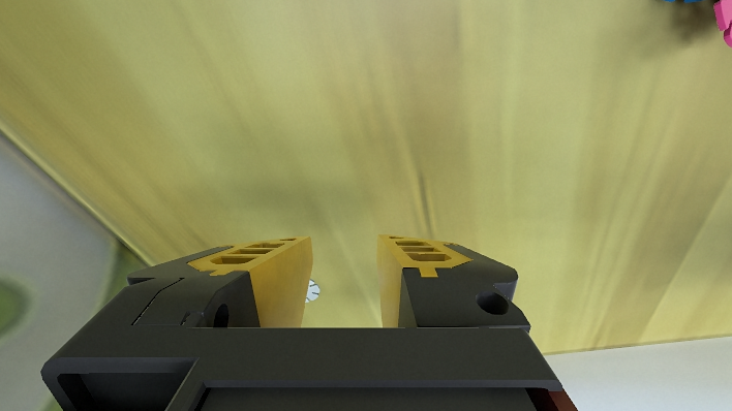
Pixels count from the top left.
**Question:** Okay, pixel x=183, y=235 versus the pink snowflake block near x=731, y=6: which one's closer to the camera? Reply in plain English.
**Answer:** Pretty sure it's the pink snowflake block near x=731, y=6.

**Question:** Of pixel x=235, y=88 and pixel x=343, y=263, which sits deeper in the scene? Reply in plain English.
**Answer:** The more distant is pixel x=343, y=263.

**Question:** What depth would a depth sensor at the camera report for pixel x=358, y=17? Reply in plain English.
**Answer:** Close to 4.7 inches.

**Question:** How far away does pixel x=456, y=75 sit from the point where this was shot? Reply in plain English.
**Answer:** 5.2 inches, roughly.

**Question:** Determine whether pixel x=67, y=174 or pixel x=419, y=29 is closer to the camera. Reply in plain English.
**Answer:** I'd say pixel x=419, y=29.

